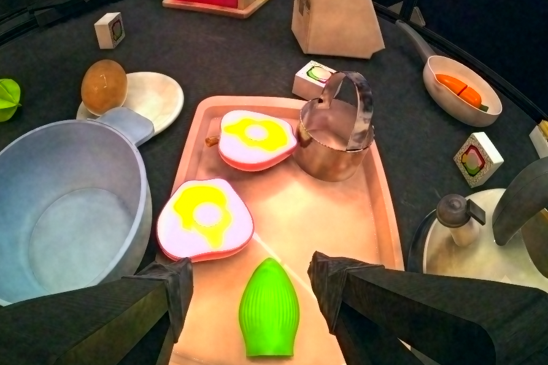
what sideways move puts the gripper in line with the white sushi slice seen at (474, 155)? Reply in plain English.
20.9 cm to the right.
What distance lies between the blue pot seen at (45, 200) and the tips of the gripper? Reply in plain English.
The gap is 16.2 cm.
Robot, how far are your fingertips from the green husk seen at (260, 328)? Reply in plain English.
Distance is 5.9 cm.
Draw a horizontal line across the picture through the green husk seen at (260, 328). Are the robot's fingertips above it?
Yes.
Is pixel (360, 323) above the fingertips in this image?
No.
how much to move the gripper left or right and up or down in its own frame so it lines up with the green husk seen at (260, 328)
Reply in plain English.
Go 0.7 cm to the right and 5.6 cm down.
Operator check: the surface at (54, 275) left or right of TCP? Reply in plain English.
Left!
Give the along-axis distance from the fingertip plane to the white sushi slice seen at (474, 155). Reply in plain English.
About 10.0 cm.
